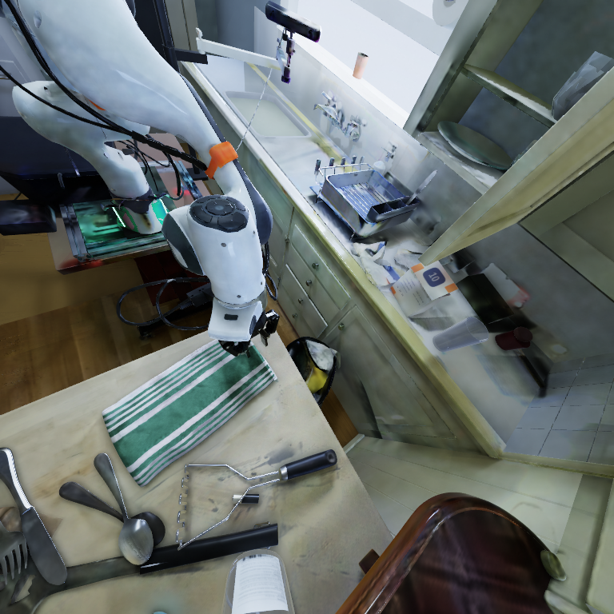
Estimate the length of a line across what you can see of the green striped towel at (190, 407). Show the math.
Real span: about 17.8 cm
Edges: (163, 371), (210, 434)
Apparent span = sqrt((210 - 163)^2 + (434 - 371)^2) = 79 px
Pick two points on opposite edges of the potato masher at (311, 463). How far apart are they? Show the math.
Real span: about 13.2 cm
Edges: (279, 475), (336, 455)
Apparent span = sqrt((336 - 279)^2 + (475 - 455)^2) = 60 px
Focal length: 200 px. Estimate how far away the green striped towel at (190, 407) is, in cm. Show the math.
Depth = focal length * real span / apparent span = 200 * 17.8 / 79 = 45.1 cm
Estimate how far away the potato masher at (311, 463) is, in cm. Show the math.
Depth = focal length * real span / apparent span = 200 * 13.2 / 60 = 44.0 cm
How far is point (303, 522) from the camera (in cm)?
40.7
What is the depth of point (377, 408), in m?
1.01
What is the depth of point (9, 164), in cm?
65.4
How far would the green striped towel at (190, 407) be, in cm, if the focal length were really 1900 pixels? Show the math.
Depth = focal length * real span / apparent span = 1900 * 17.8 / 79 = 428.1 cm
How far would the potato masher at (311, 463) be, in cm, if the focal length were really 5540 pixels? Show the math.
Depth = focal length * real span / apparent span = 5540 * 13.2 / 60 = 1218.8 cm
